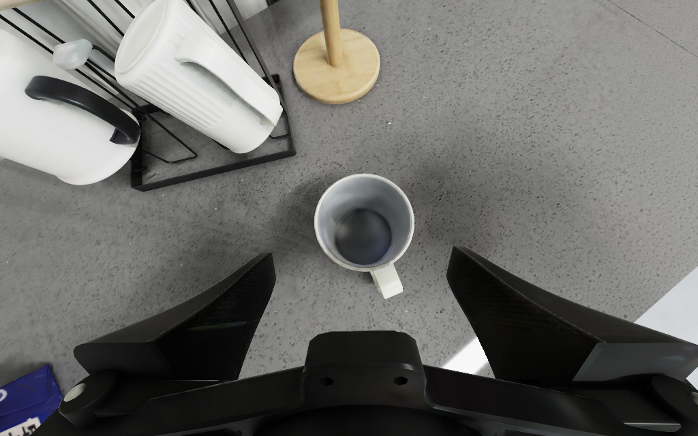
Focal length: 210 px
Camera-to-pixel column 556, row 225 range? Answer in a sentence. By my estimate, pixel column 556, row 225 is 258 millimetres from the camera.
Let me know the depth of the black wire cup rack located at column 77, row 54. Answer in a sentence. Relative to the camera, the black wire cup rack located at column 77, row 54 sits at a depth of 144 millimetres.
Depth reading at pixel column 10, row 219? Answer in a sentence. Looking through the camera, pixel column 10, row 219 is about 300 millimetres away.
Estimate how far the wooden mug tree located at column 347, row 60 lies from the white ribbed mug located at column 171, row 37 in the physical scene. Answer in a sentence. The 3D distance between the white ribbed mug located at column 171, row 37 and the wooden mug tree located at column 347, row 60 comes to 239 millimetres.
How far away from the viewer does the white ribbed mug located at column 171, row 37 sit? Answer in a sentence. The white ribbed mug located at column 171, row 37 has a depth from the camera of 137 millimetres.
